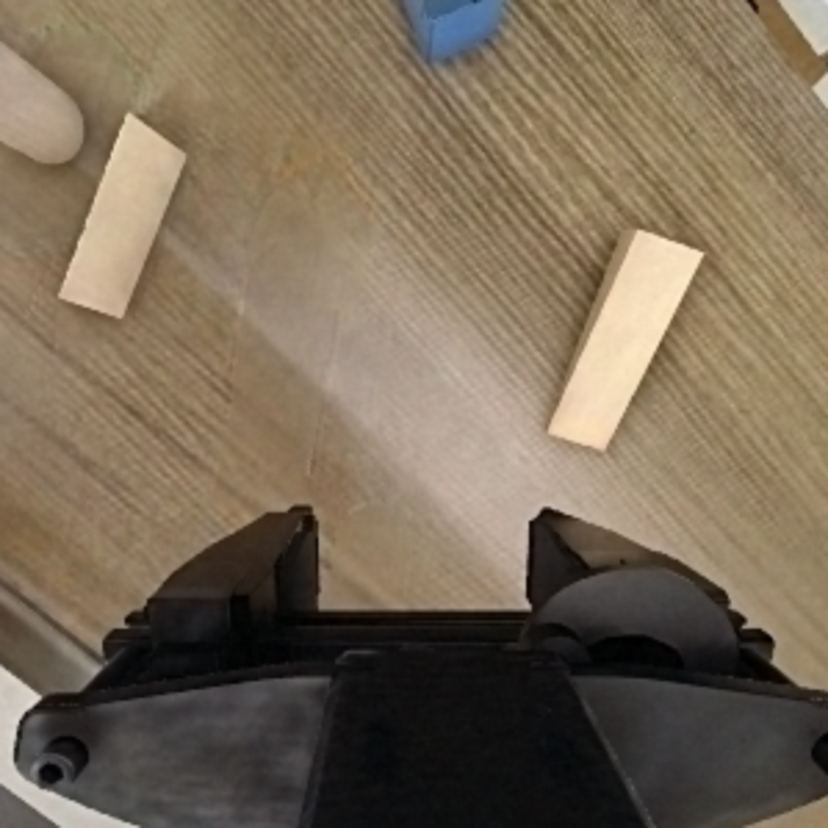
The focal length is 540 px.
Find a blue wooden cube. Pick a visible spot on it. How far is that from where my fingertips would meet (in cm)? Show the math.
Where the fingertips would meet: at (424, 555), depth ≈ 12.8 cm
Blue wooden cube: at (474, 29), depth ≈ 20.6 cm
Ahead = object depth - fingertip depth = 20.6 - 12.8 = 7.8 cm
Right of the fingertips ≈ 2.2 cm
Down from the fingertips ≈ -18.8 cm
Distance = sqrt(ahead^2 + right^2 + down^2) = sqrt(7.8^2 + 2.2^2 + (-18.8)^2) = 20.5 cm
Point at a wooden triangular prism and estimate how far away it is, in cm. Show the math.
Position in the image: (117, 272)
Edges: (91, 308), (157, 133)
Size in pixels = sqrt((157 - 91)^2 + (308 - 133)^2) = 187 px
True size ≈ 7.4 cm
Distance from the camera = focal length * true size / size in pixels = 540 * 7.4 / 187 = 21.4 cm
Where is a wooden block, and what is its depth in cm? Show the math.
Position in the image: (635, 314)
Edges: (583, 445), (663, 238)
Size in pixels = sqrt((663 - 583)^2 + (445 - 238)^2) = 222 px
True size ≈ 8.9 cm
Distance from the camera = focal length * true size / size in pixels = 540 * 8.9 / 222 = 21.6 cm
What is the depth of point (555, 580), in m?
0.104
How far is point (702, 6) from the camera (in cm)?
21.6
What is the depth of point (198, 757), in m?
0.064
